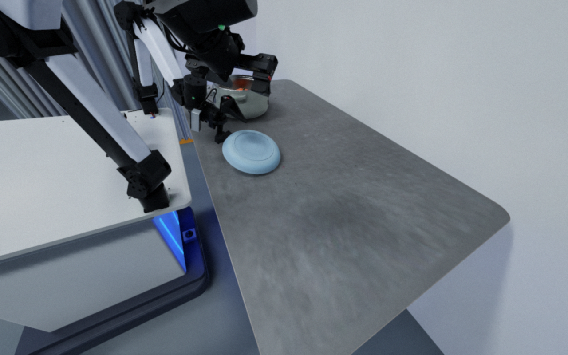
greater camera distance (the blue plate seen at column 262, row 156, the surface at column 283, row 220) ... blue plate seen at column 262, row 156
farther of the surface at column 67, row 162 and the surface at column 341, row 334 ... surface at column 67, row 162
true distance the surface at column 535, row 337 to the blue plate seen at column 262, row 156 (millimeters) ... 1016
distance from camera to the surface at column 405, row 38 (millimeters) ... 678
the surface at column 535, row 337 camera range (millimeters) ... 583
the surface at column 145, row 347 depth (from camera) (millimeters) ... 834
